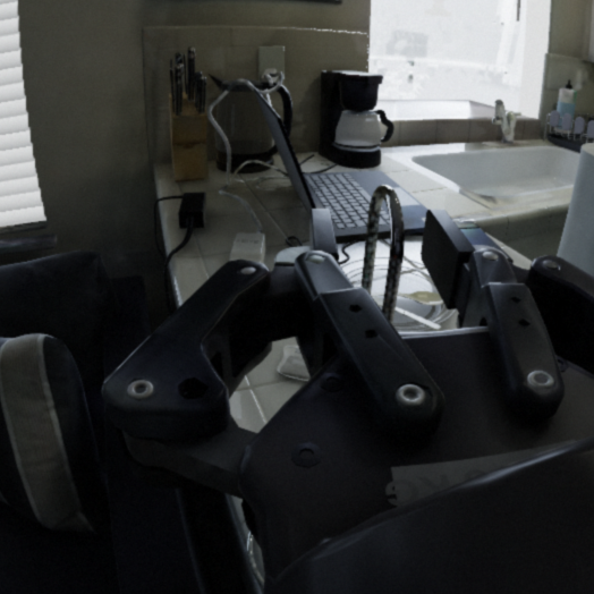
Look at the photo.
pixel (413, 344) depth estimate - 9.5 cm.
the metal paper towel holder seen at (388, 197) or the wooden knife block seen at (189, 132) farther away - The wooden knife block.
pixel (177, 115)-to-black appliance seen at (336, 86) depth gap - 20.0 cm.
more distant of the coffee pot seen at (366, 136) / the dish rack seen at (571, 141) - The dish rack.
